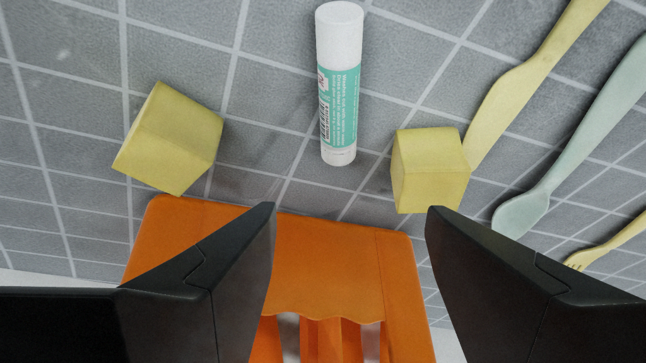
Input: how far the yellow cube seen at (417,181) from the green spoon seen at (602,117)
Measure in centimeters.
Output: Straight line: 10.2 cm.
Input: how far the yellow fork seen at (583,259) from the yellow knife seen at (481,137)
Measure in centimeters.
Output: Straight line: 20.3 cm.
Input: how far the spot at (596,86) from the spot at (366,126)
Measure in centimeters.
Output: Straight line: 11.8 cm.
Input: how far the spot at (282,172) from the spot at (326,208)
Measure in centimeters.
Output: Straight line: 4.9 cm.
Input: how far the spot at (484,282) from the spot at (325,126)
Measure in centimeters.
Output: Straight line: 12.2 cm.
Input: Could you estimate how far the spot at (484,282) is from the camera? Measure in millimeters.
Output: Around 78 mm.
